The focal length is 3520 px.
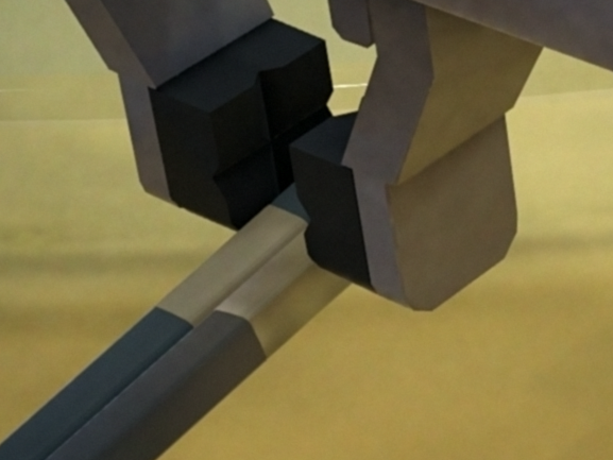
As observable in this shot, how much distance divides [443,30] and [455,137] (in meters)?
0.022

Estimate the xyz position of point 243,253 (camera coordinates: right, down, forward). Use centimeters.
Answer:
(-0.7, 0.2, 37.7)

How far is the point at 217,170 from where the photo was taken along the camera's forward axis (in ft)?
1.234

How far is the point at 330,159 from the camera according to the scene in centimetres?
36.0

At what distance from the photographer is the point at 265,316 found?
14.51 inches

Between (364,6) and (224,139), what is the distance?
1.54 inches

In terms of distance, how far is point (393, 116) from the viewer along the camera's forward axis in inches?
13.63

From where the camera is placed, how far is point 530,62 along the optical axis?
356 millimetres

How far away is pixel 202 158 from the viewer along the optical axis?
1.236 feet

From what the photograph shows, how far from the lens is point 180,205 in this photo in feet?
1.266

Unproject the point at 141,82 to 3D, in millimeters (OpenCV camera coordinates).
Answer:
(-18, -16, 378)

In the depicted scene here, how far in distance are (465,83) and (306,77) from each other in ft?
0.125

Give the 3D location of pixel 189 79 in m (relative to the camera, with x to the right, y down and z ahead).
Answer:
(-0.013, -0.016, 0.378)

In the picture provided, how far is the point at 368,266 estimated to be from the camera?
1.195 ft

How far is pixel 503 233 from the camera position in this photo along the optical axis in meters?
0.370
